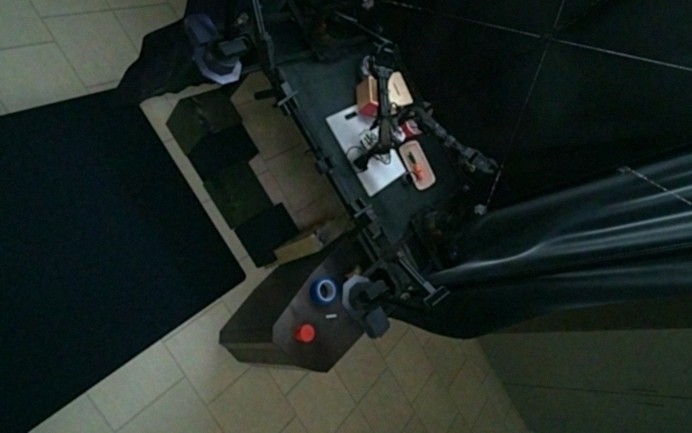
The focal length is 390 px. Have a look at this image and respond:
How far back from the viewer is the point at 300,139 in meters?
2.449

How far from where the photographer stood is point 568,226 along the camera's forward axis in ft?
4.563

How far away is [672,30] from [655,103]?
0.242 meters

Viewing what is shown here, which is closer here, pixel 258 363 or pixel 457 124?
pixel 258 363

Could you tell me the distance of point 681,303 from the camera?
2.119 m

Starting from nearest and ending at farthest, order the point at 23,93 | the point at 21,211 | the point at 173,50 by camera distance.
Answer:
the point at 173,50 → the point at 21,211 → the point at 23,93

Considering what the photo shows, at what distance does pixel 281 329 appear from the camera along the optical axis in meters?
1.452

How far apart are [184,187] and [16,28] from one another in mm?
934

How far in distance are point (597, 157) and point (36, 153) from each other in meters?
2.286

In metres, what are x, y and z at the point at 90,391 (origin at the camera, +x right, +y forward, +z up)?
(-0.983, 1.518, -0.673)

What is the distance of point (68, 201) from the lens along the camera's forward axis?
64.01 inches

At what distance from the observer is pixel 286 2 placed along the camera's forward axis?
1.579 metres

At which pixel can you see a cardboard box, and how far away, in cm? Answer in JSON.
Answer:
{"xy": [302, 240], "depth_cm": 173.1}

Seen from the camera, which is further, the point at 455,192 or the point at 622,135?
the point at 455,192

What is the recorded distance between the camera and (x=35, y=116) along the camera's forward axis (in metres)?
1.633

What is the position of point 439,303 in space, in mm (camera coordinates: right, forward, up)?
(271, 1139, -251)

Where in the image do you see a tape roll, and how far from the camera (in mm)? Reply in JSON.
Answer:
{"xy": [331, 285], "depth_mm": 1590}

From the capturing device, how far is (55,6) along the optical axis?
179.3 centimetres

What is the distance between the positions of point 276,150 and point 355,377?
4.556 ft
